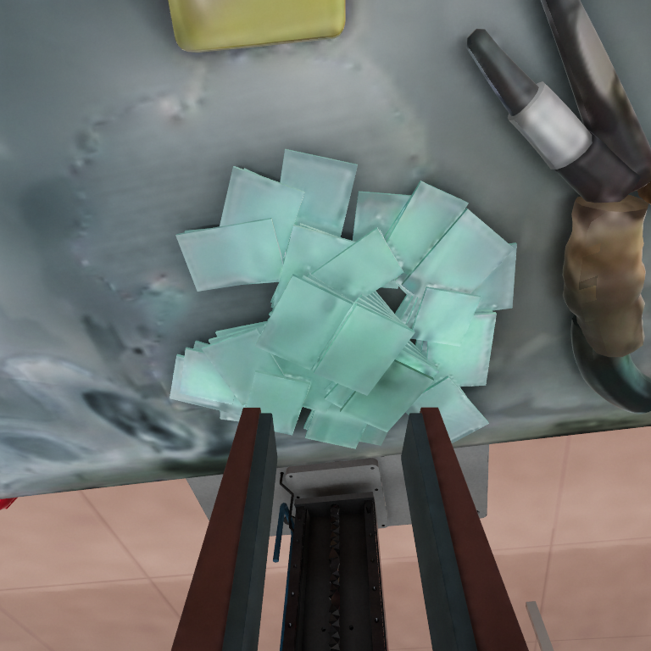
[request] Need depth of the brown handled pliers at pixel (614, 159) from the camera. Report lengths in m. Leave out the unit.
[reply] 0.120
[request] Give me the range from the camera to the green spacer at pixel (372, 341). Report lengths in m. Leave out the unit.
[reply] 0.150
[request] Camera distance of the surface at (463, 492) (m)? Leave out the unit.
[reply] 0.084
[request] Estimate depth: the surface at (397, 417). Report lengths in m. Leave out the unit.
[reply] 0.177
[request] Need depth of the surface at (406, 339) from the camera. Report lengths in m. Leave out the unit.
[reply] 0.149
[request] Any idea how far the green spacer at pixel (372, 341) is from the brown handled pliers at pixel (614, 159) (m)? Leave out the unit.
[reply] 0.091
[request] In this image, which is closer: the surface at (368, 477) or the surface at (358, 300)?
[reply] surface at (358, 300)
